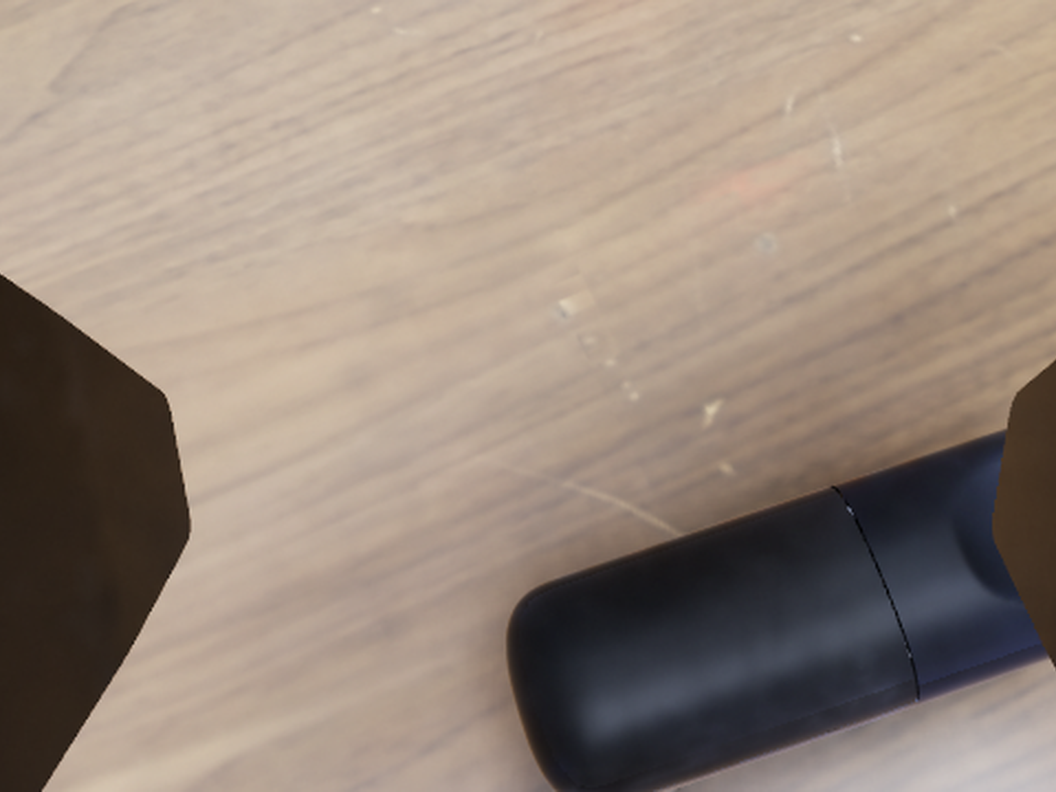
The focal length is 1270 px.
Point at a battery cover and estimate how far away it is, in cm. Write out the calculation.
Position in the image: (608, 650)
Opposite edges: (517, 714), (885, 589)
Size in the image = sqrt((885 - 517)^2 + (714 - 589)^2) = 389 px
Actual size ≈ 6.7 cm
Depth = focal length * actual size / size in the image = 1270 * 6.7 / 389 = 21.9 cm
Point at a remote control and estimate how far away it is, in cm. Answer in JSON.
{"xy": [929, 498], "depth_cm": 22.6}
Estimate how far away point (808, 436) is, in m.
0.25
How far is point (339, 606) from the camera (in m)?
0.24
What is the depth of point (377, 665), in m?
0.24
